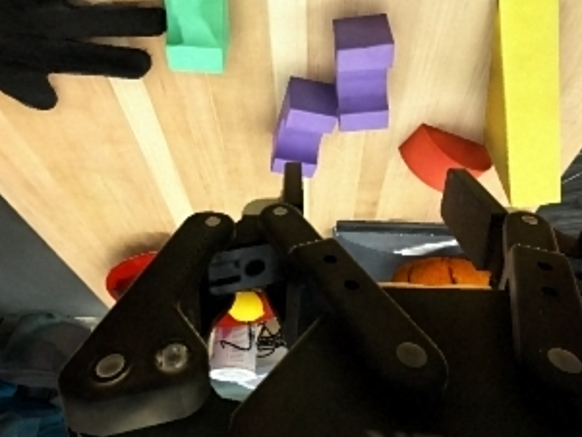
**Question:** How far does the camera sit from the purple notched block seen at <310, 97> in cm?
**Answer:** 30 cm

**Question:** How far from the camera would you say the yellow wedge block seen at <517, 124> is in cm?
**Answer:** 29 cm

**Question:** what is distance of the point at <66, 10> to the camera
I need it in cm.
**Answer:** 25 cm

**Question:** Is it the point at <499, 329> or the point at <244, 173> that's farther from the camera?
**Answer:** The point at <244, 173>

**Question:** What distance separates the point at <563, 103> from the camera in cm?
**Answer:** 33 cm

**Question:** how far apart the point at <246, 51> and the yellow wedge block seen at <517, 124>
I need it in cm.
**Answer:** 21 cm

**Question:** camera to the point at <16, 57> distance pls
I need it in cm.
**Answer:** 28 cm

